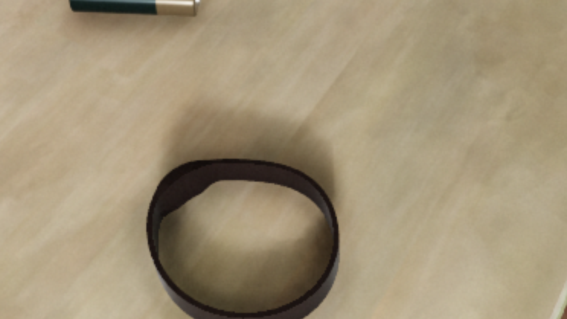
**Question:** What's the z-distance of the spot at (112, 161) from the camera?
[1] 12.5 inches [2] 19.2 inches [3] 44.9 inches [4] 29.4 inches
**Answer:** [1] 12.5 inches

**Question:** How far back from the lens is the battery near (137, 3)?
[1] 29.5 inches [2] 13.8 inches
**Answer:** [2] 13.8 inches

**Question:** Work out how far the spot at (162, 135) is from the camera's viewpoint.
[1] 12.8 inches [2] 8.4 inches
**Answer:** [1] 12.8 inches

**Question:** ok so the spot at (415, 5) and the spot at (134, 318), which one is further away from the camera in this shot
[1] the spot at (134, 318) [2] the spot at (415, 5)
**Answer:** [2] the spot at (415, 5)

